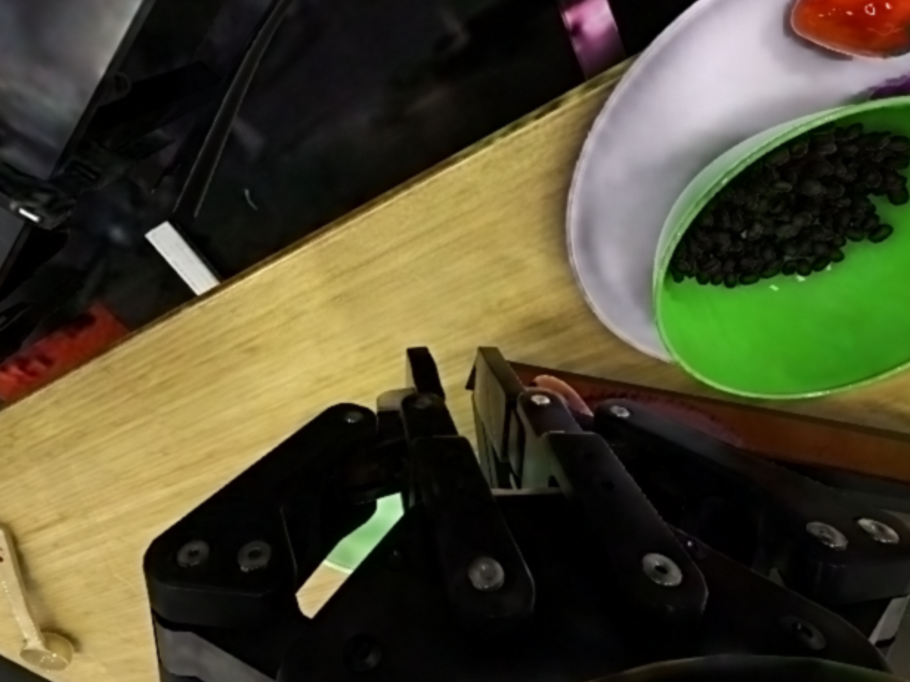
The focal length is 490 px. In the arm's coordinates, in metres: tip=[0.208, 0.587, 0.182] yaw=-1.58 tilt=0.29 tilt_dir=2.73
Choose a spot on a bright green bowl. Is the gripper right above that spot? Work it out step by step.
Bright green bowl: at (893, 306)
Going straight down, the gripper lands at: (442, 208)
Gap right in the picture ≈ 0.244 m
Gap up in the picture ≈ -0.024 m
Picture right, in the arm's axes = (cos(yaw), sin(yaw)) = (cos(-1.58), sin(-1.58)) = (-0.009, -1.000)
Picture up, in the arm's axes = (-sin(yaw), cos(yaw)) = (1.000, -0.009)
Move = gap right · picture right + gap up · picture up = 0.244 · (-0.009, -1.000) + (-0.024) · (1.000, -0.009) = (-0.026, -0.244) m
Goal = tip + move = (0.208, 0.587) + (-0.026, -0.244) = (0.182, 0.343) m
Distance to move = √((-0.026)² + (-0.244)²) = 0.245 m
Lined up (within 0.02 m)? 0.245 ≥ 0.02, so no
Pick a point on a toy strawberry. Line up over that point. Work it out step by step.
Toy strawberry: at (897, 3)
Going straight down, the gripper lands at: (442, 208)
Gap right in the picture ≈ 0.178 m
Gap up in the picture ≈ 0.117 m
Picture right, in the arm's axes = (cos(yaw), sin(yaw)) = (cos(-1.58), sin(-1.58)) = (-0.009, -1.000)
Picture up, in the arm's axes = (-sin(yaw), cos(yaw)) = (1.000, -0.009)
Move = gap right · picture right + gap up · picture up = 0.178 · (-0.009, -1.000) + 0.117 · (1.000, -0.009) = (0.115, -0.179) m
Goal = tip + move = (0.208, 0.587) + (0.115, -0.179) = (0.323, 0.408) m
Distance to move = √(0.115² + (-0.179)²) = 0.213 m
Lined up already (within 0.02 m)? 0.213 ≥ 0.02, so no
